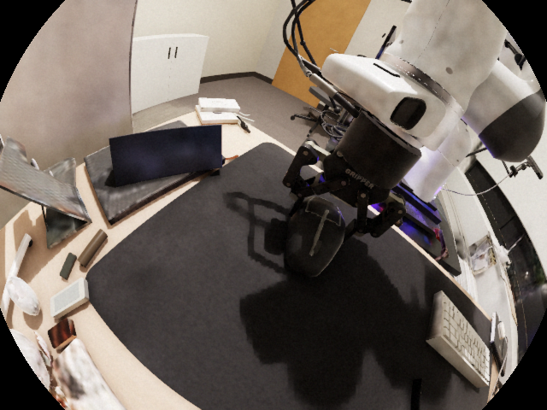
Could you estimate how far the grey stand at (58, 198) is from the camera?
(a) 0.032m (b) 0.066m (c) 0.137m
c
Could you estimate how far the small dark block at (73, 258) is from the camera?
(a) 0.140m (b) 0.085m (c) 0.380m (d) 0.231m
a
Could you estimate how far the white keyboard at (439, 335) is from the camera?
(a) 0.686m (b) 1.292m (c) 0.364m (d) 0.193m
d
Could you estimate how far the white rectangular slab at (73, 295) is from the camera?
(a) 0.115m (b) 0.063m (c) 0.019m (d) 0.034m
a
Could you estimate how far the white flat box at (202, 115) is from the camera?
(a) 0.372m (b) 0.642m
a
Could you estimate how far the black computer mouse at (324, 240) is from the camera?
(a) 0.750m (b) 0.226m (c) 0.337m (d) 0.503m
b
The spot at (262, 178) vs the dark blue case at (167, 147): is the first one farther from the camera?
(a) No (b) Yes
b
